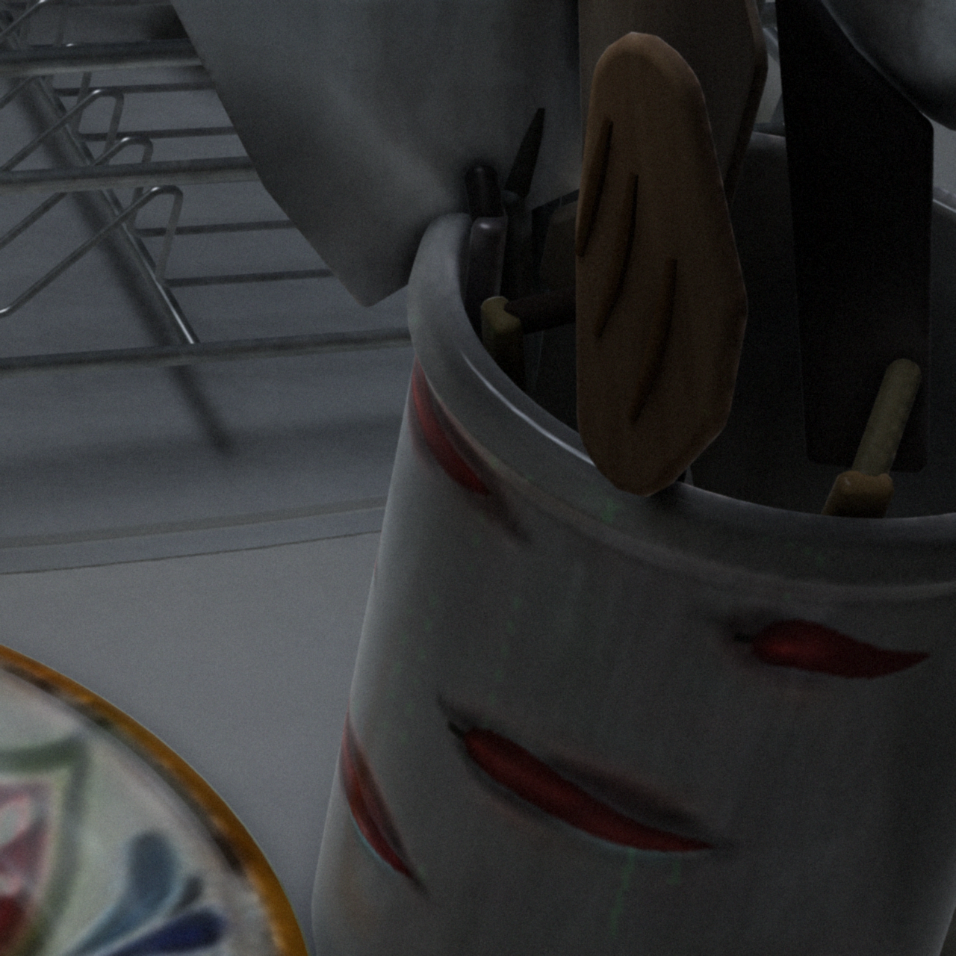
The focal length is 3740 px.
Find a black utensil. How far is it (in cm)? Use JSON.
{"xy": [862, 153], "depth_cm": 68.4}
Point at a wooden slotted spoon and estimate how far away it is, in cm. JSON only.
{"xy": [681, 290], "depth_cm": 62.1}
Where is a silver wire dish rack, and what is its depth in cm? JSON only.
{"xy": [203, 171], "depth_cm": 89.8}
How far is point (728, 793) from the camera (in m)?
0.712
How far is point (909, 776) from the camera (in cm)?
72.3
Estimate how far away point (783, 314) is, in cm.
80.2
